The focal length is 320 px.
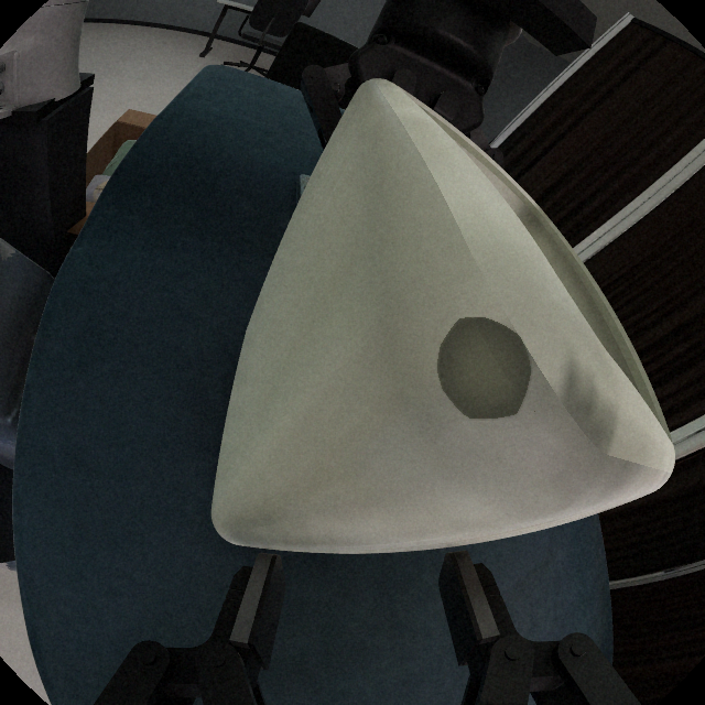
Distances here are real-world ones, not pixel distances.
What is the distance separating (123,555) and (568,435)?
0.197 meters

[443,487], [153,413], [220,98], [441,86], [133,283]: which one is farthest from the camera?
[220,98]

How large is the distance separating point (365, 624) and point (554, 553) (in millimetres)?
289

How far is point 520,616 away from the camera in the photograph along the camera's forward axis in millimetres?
221

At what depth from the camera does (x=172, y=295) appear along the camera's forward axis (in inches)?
8.12

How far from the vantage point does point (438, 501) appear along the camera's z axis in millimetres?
20

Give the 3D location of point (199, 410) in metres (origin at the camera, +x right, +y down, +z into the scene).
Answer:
(-0.095, 0.036, 0.182)

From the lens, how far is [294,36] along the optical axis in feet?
2.614

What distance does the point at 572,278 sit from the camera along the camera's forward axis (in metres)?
0.112

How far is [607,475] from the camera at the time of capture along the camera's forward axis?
0.061 ft

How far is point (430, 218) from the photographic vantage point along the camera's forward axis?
2.2 cm

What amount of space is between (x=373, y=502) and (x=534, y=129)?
127.4 centimetres

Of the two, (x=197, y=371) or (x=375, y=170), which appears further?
(x=197, y=371)

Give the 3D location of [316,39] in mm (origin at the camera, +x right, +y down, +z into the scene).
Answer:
(-140, -1228, 823)

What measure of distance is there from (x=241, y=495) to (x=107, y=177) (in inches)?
35.75

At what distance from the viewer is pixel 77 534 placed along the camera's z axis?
0.347ft

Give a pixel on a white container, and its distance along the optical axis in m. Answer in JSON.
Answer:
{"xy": [346, 408], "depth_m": 0.025}

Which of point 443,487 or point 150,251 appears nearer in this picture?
point 443,487
